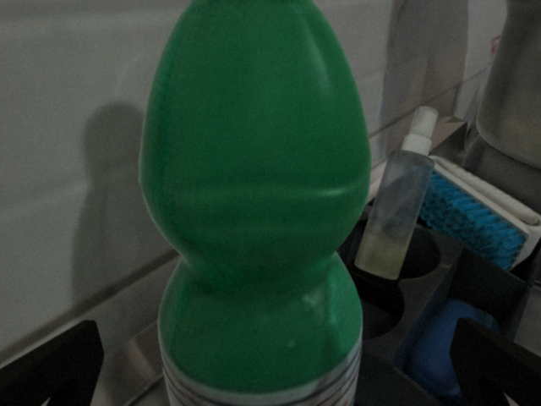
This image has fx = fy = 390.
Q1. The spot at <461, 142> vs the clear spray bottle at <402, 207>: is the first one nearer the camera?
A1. No

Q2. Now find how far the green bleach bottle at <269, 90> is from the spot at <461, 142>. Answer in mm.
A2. Roughly 604 mm

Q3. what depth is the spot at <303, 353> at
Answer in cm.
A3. Roughly 13.1 cm

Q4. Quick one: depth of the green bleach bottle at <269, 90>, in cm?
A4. Roughly 9.5 cm

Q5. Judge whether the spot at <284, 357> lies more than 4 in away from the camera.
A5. Yes

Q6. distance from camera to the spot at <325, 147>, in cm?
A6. Roughly 10.2 cm

